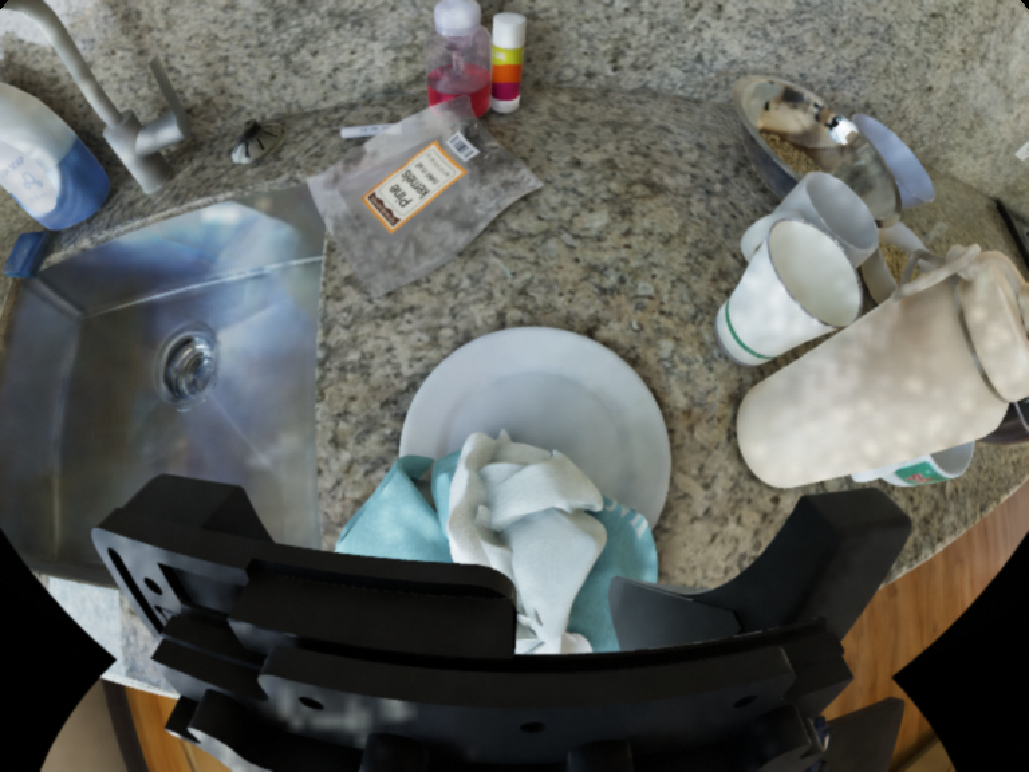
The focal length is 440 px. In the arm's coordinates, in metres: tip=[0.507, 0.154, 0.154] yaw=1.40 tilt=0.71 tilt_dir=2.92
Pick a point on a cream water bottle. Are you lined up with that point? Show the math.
Cream water bottle: at (856, 381)
Spot straight below the gripper: (505, 570)
Gap right in the image ≈ 0.182 m
Gap up in the image ≈ 0.088 m
Image right, in the arm's axes = (cos(yaw), sin(yaw)) = (cos(1.40), sin(1.40)) = (0.170, 0.985)
Image up, in the arm's axes = (-sin(yaw), cos(yaw)) = (-0.985, 0.170)
Move = gap right × image right + gap up × image up = 0.182 × (0.170, 0.985) + 0.088 × (-0.985, 0.170) = (-0.056, 0.194) m
Goal = tip + move = (0.507, 0.154) + (-0.056, 0.194) = (0.451, 0.348) m
Distance to move = √((-0.056)² + 0.194²) = 0.202 m
Lined up (within 0.02 m)? 0.202 ≥ 0.02, so no
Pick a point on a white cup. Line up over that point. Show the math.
White cup: at (805, 264)
Spot straight below the gripper: (505, 570)
Gap right in the image ≈ 0.234 m
Gap up in the image ≈ 0.212 m
Image right, in the arm's axes = (cos(yaw), sin(yaw)) = (cos(1.40), sin(1.40)) = (0.170, 0.985)
Image up, in the arm's axes = (-sin(yaw), cos(yaw)) = (-0.985, 0.170)
Move = gap right × image right + gap up × image up = 0.234 × (0.170, 0.985) + 0.212 × (-0.985, 0.170) = (-0.169, 0.267) m
Goal = tip + move = (0.507, 0.154) + (-0.169, 0.267) = (0.338, 0.421) m
Distance to move = √((-0.169)² + 0.267²) = 0.316 m
Lined up already (within 0.02 m)? 0.316 ≥ 0.02, so no
